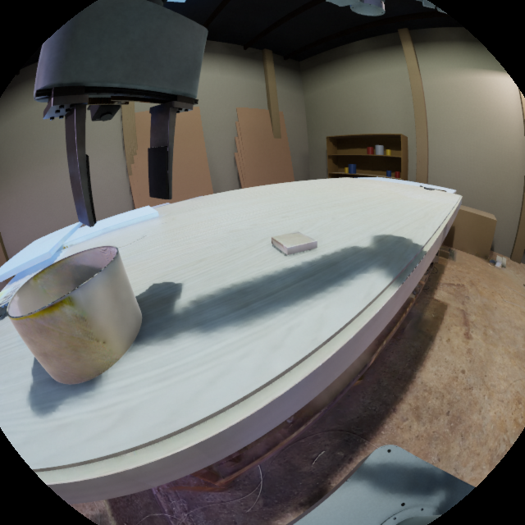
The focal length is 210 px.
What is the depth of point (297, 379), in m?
0.111
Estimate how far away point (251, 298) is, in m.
0.185
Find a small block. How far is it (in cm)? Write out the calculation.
Pixel: (304, 241)
Endpoints: (275, 246), (314, 239)
Size in the image = √((314 − 275)² + (246 − 239)²) = 40 px
Physical size ≈ 5.2 cm
Distance from the camera = focal length × physical size / size in the image = 210 × 5.2 / 40 = 27.3 cm
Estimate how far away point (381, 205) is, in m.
0.517
